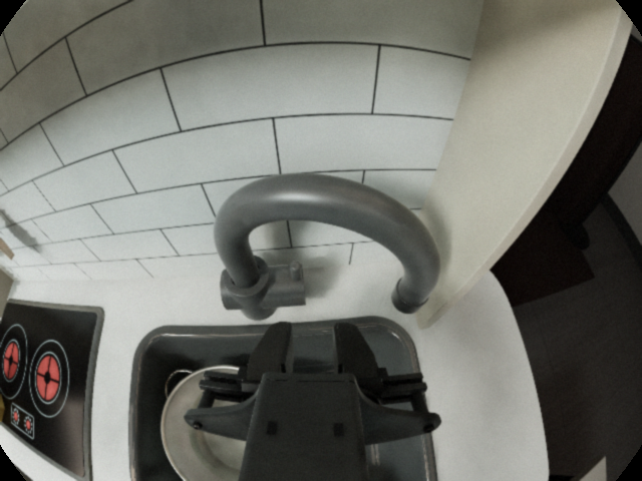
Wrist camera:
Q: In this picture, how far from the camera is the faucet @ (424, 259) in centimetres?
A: 10.5cm
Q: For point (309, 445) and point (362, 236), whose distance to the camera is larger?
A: point (362, 236)
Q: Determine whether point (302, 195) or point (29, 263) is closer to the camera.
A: point (302, 195)
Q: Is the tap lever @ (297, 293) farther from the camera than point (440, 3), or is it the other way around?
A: the tap lever @ (297, 293)
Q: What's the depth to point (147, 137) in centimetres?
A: 11.2cm
